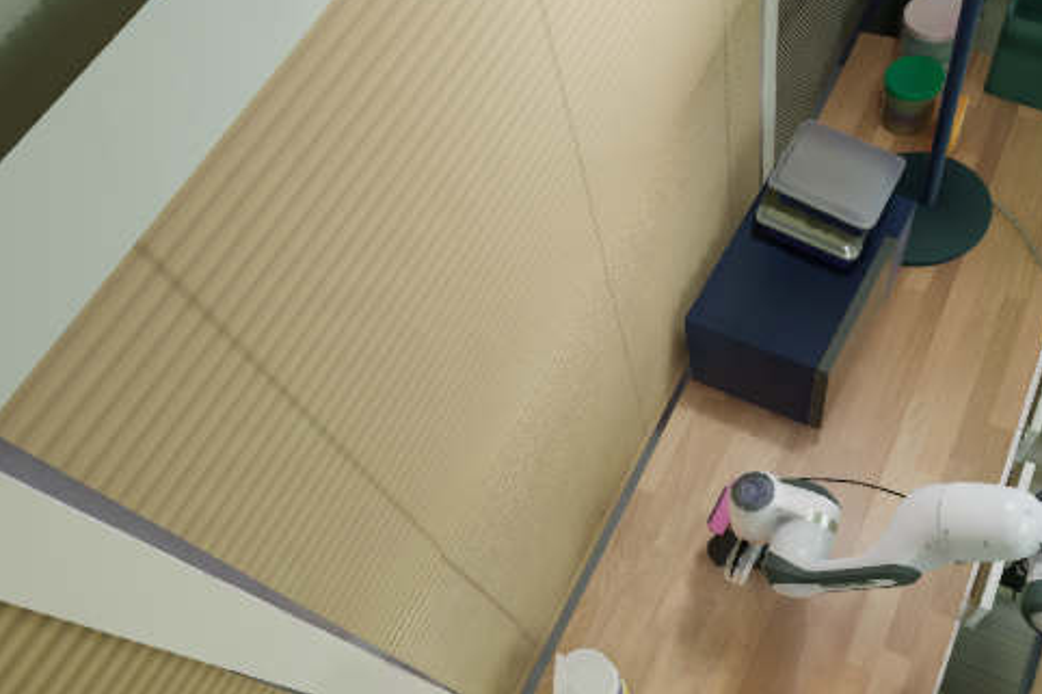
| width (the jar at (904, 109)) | 0.12 m |
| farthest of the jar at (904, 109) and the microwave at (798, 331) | the jar |
